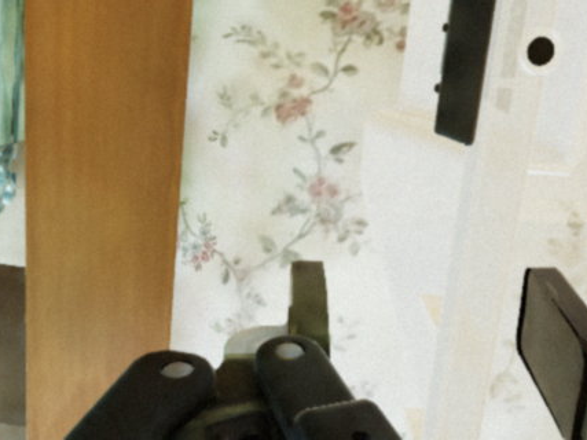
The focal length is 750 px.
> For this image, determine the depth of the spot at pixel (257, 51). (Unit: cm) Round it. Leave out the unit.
43
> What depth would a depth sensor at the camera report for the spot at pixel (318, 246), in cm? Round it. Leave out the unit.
45
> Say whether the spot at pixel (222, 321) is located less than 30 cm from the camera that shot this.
no
